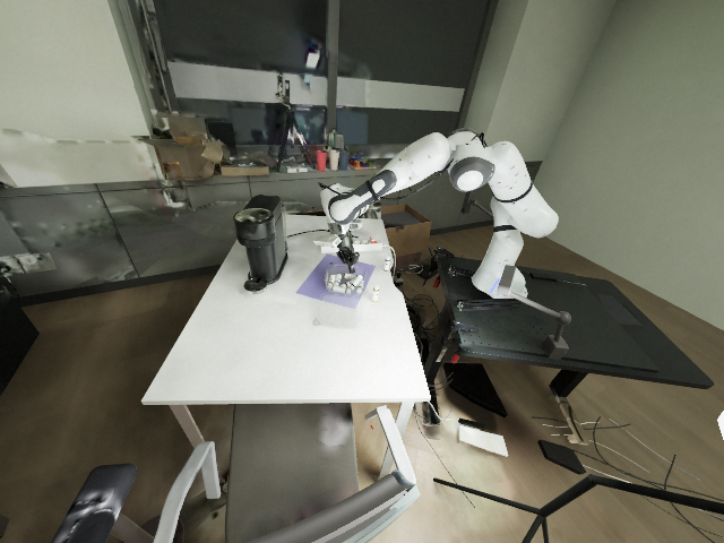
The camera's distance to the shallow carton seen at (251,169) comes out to 2040 mm.
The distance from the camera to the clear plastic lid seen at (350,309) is 1075 mm.
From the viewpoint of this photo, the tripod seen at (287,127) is 2100 mm away.
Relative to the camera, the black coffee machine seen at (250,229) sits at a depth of 996 mm.
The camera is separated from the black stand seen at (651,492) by 592 mm.
